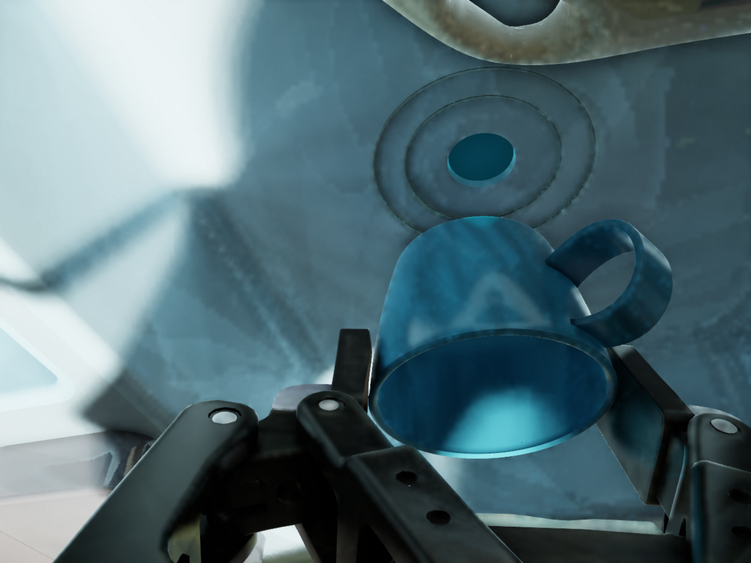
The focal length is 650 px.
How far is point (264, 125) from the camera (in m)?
0.166
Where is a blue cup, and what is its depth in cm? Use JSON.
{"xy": [503, 389], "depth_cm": 18.5}
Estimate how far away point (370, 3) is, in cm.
14.2
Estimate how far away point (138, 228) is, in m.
0.157
